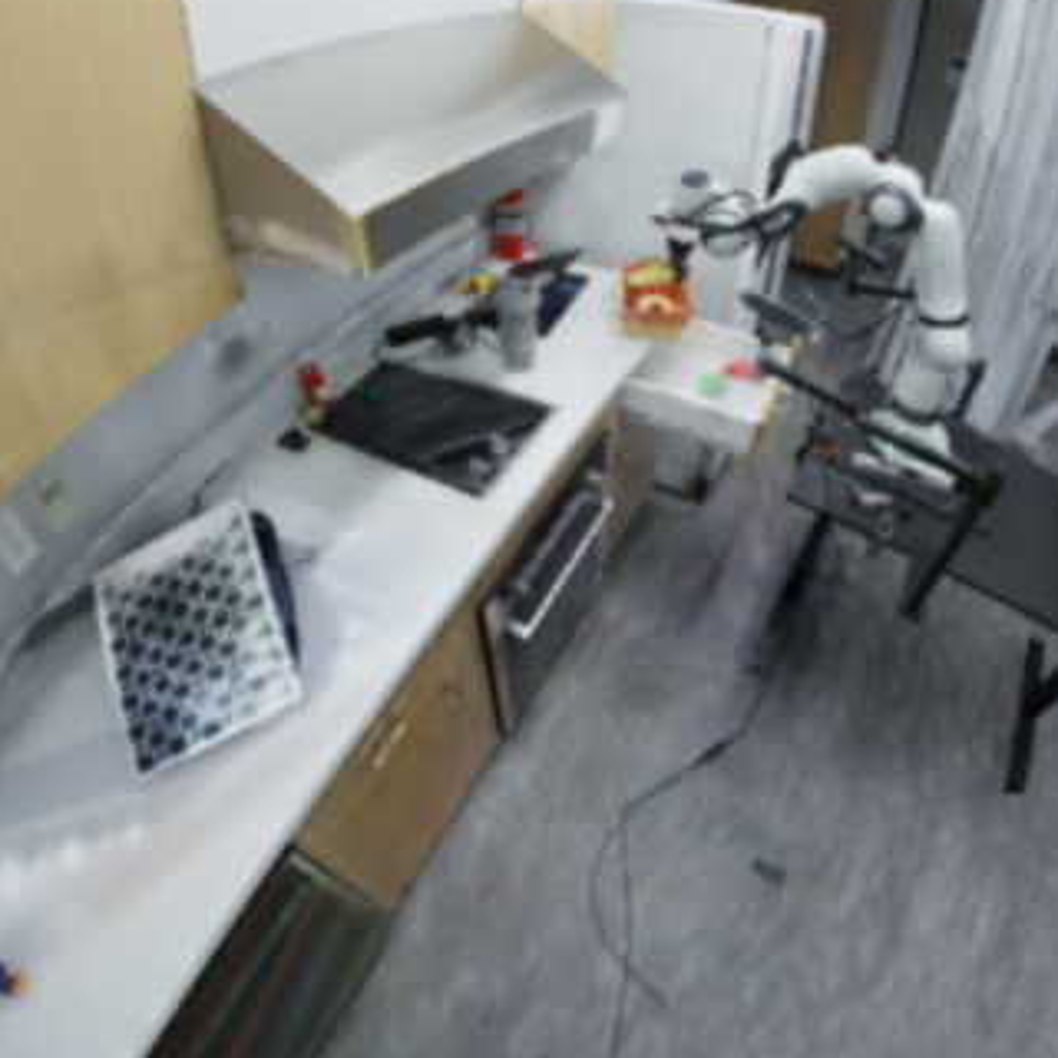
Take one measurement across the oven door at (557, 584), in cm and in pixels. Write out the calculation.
Real size: about 55.5 cm
Endpoints: (491, 696), (609, 499)
Size in pixels = sqrt((609 - 491)^2 + (696 - 499)^2) = 230 px
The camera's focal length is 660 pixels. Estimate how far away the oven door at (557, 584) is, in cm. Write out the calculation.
Depth = focal length * real size / size in pixels = 660 * 55.5 / 230 = 159.3 cm
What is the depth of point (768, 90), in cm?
129.5
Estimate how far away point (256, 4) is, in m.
0.52
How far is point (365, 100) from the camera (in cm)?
64.7
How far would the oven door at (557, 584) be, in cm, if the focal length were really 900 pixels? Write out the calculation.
Depth = focal length * real size / size in pixels = 900 * 55.5 / 230 = 217.2 cm
